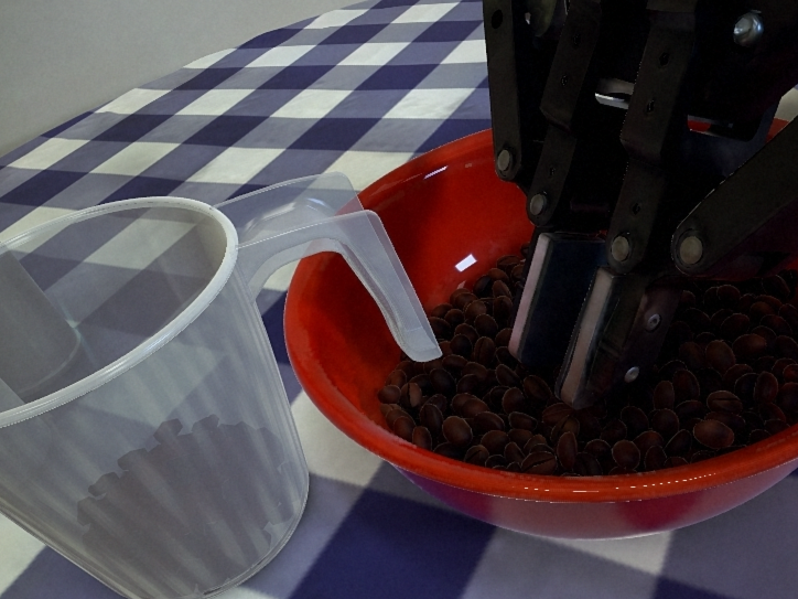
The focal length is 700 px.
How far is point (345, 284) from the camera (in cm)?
21.4
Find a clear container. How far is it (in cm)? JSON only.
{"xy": [142, 354], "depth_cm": 13.2}
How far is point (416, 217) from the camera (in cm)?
23.9
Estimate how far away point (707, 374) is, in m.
0.190
